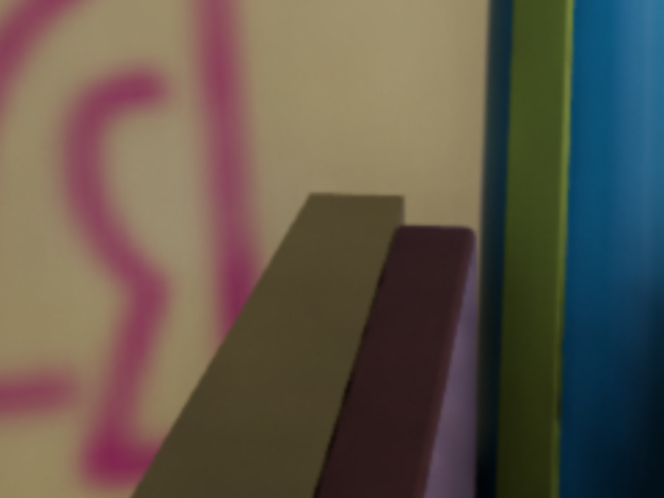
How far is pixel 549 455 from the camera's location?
82 mm

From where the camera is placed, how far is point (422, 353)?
69mm

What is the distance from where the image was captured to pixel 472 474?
0.083 m

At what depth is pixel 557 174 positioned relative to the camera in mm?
83

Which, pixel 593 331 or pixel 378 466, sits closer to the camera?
pixel 378 466

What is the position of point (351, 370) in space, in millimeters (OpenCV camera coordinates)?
(1, 4, 67)

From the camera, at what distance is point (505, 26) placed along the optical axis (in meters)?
0.087

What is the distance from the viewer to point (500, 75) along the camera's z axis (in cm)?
8.7

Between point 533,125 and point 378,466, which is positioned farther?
point 533,125

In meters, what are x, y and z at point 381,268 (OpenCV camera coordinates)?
(0.002, 0.001, 0.075)

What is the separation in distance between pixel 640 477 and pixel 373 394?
19mm

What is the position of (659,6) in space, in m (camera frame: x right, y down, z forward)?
(0.014, -0.010, 0.085)

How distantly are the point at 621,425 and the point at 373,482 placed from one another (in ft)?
0.078

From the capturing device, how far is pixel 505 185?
85mm

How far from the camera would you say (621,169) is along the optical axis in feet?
0.273

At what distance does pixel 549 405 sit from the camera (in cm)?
8.2

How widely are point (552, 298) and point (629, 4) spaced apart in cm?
1.3
